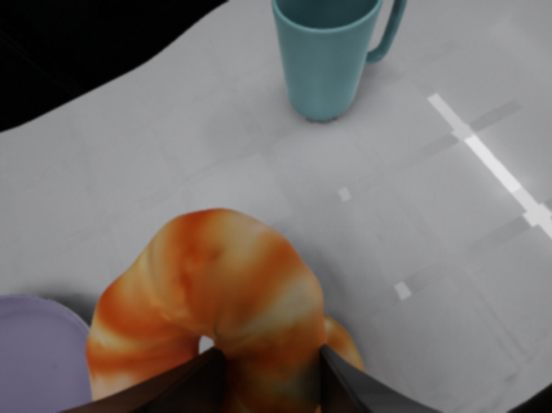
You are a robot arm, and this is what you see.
Operator: Please report the distance between the lens and the teal mug seen at column 326, row 60.
Robot: 165 mm.
Operator: What's the depth to the point at column 191, row 315?
Robot: 91 mm.
Operator: How far from the teal mug seen at column 326, row 60 is the point at column 191, row 315?
Robot: 179 mm.
Operator: Of the point at column 57, row 168 and the point at column 54, row 358, which sits deeper in the scene?
Robot: The point at column 57, row 168.
Operator: Could you tell me how far apart the point at column 180, row 163 and the point at column 54, row 358 really are?
Robot: 200 mm.
Operator: checking depth order, the point at column 327, row 240 or the point at column 204, row 297 nearer the camera?
Robot: The point at column 204, row 297.
Operator: What's the z-distance of the point at column 180, row 163 from the camera?
Robot: 249 mm.
